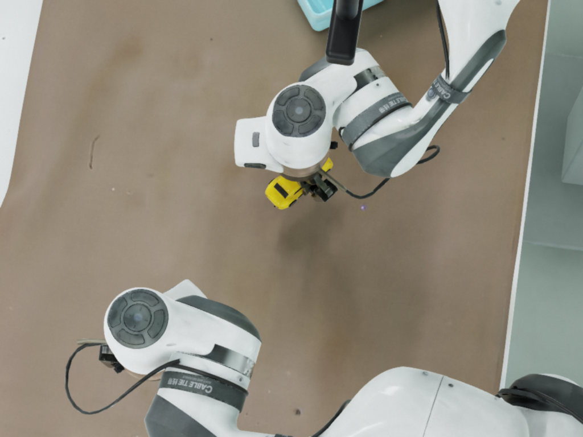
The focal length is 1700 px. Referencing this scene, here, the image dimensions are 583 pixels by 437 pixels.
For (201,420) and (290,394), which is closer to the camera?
(201,420)

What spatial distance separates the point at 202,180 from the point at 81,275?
0.234m

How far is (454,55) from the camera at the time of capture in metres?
2.155

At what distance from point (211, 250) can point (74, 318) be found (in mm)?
231

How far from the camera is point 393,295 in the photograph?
256.7 cm

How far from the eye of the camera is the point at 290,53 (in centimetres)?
266.0

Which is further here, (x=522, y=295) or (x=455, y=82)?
(x=522, y=295)

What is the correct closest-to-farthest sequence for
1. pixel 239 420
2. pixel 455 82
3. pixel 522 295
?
pixel 455 82 < pixel 239 420 < pixel 522 295

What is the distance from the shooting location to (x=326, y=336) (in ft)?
8.370

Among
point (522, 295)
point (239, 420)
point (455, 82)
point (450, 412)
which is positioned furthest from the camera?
point (522, 295)

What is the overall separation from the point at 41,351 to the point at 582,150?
3.744 ft

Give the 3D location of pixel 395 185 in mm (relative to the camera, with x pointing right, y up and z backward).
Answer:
(159, 50, -2608)

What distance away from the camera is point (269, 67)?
265.4 centimetres

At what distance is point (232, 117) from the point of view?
2.634m

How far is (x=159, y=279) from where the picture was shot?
8.438 feet

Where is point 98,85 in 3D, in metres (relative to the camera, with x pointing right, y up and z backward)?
(-0.299, 0.207, -2.647)

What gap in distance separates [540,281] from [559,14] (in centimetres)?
56.1

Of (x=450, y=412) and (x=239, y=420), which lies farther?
(x=239, y=420)

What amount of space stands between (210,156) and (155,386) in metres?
0.364

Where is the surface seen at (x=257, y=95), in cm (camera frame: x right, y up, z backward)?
(-5.3, 19.0, -264.3)

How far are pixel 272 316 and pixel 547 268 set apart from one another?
3.125 ft

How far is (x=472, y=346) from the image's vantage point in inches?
100.32

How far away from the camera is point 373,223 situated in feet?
8.510
